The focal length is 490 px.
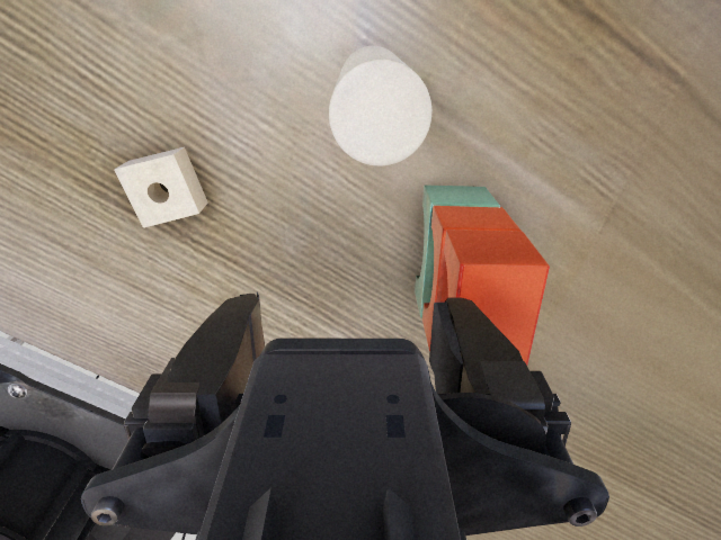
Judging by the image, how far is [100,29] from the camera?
207 millimetres

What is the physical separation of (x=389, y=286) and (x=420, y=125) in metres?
0.136

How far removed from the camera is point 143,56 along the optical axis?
0.694 feet

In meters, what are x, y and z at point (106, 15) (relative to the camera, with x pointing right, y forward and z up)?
(-0.106, 0.204, 0.107)

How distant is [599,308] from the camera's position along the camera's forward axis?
270mm

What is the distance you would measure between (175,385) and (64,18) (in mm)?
186

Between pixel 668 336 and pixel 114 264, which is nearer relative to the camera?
pixel 114 264

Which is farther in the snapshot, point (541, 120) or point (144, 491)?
point (541, 120)

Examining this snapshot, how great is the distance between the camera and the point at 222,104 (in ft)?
0.724

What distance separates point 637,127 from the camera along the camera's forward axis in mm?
226

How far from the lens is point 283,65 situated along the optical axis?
213mm

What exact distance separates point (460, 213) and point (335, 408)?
0.151m

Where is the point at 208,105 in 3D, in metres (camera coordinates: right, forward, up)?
(-0.069, 0.221, 0.075)

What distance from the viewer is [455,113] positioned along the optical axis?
0.223 metres

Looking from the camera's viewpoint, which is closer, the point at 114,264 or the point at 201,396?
the point at 201,396

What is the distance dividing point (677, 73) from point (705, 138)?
3.6 cm

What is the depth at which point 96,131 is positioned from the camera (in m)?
0.226
